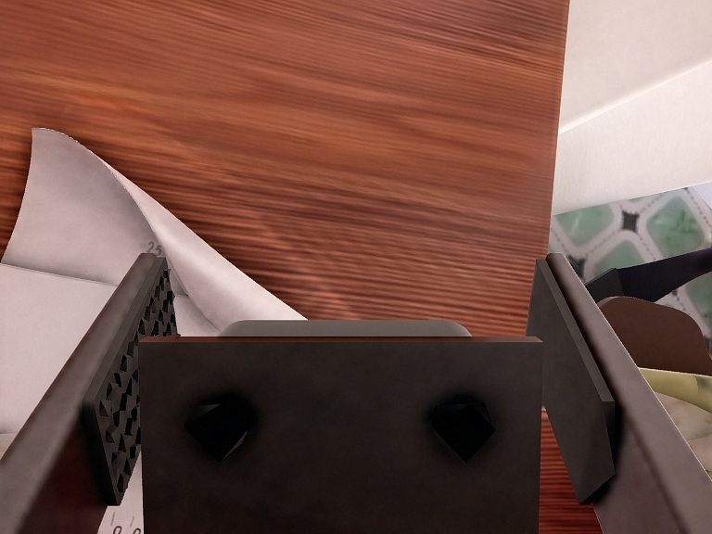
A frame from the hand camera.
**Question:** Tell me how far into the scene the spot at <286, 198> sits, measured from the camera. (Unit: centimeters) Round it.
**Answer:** Close to 31 centimeters.

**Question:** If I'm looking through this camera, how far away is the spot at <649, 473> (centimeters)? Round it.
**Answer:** 10 centimeters or so.

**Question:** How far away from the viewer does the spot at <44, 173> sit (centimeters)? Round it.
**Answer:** Close to 27 centimeters.

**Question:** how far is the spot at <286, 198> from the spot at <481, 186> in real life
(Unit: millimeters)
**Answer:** Estimated: 96 millimeters.

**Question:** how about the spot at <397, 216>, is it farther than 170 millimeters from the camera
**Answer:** Yes

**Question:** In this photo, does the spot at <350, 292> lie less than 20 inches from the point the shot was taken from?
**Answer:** Yes

